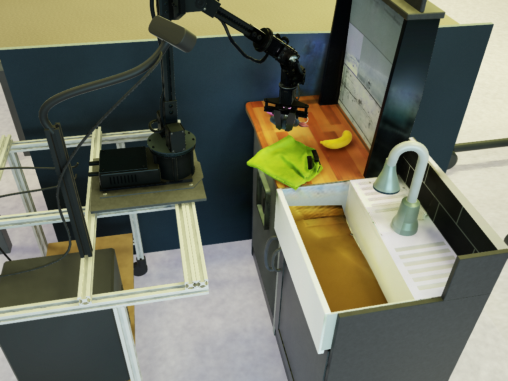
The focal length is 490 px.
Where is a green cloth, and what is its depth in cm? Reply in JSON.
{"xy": [302, 166], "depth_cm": 110.1}
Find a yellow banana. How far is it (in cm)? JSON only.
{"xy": [344, 141], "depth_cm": 116.4}
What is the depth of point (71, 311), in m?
0.82
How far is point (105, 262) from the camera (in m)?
1.01
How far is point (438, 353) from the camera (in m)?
0.93
